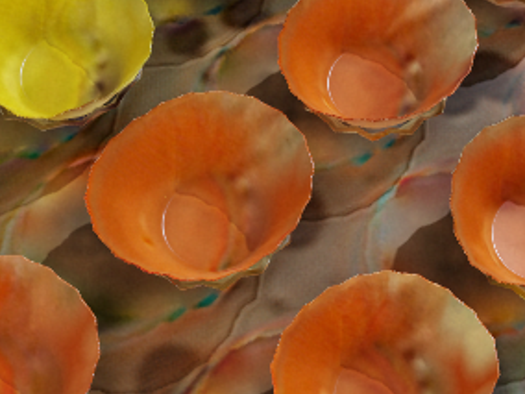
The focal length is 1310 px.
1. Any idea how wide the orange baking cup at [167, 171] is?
1.8 in
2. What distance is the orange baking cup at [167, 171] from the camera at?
11.4 in
